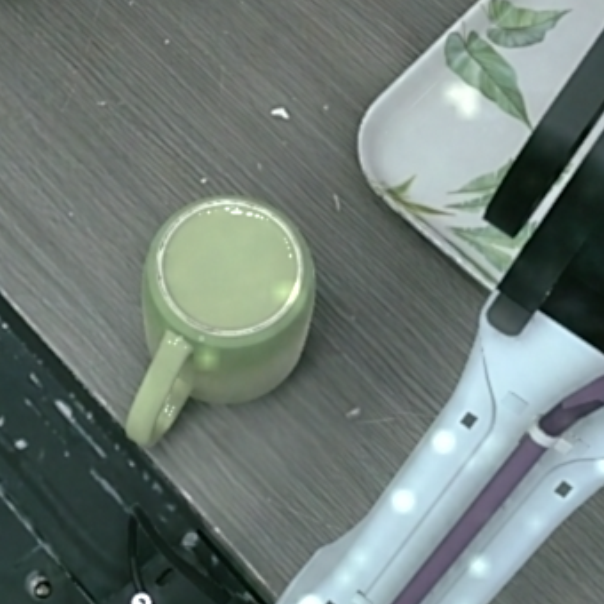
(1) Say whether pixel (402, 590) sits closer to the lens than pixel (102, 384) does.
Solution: Yes
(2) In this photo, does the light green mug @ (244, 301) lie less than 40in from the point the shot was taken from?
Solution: Yes
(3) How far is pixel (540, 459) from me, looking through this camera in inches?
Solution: 13.7in
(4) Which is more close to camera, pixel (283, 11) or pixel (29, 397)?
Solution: Pixel (29, 397)
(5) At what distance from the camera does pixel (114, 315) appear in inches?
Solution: 25.9in
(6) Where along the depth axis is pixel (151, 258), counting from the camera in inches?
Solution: 22.8in
